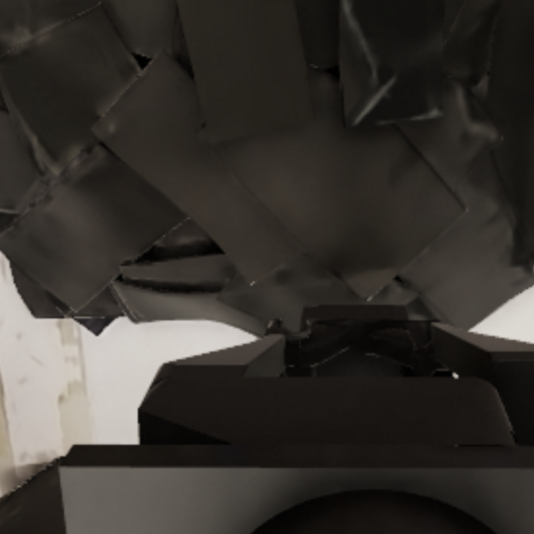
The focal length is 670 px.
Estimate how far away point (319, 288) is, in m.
0.321
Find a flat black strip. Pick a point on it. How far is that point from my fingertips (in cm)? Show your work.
Where the fingertips would meet: at (358, 345), depth ≈ 21.5 cm
Flat black strip: at (247, 8), depth ≈ 26.1 cm
Ahead = object depth - fingertip depth = 26.1 - 21.5 = 4.6 cm
Right of the fingertips ≈ -4.2 cm
Down from the fingertips ≈ -11.9 cm
Distance = √(ahead² + right² + down²) = √(4.6² + (-4.2)² + (-11.9)²) = 13.4 cm
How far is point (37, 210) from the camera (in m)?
0.313
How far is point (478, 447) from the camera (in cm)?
11.3
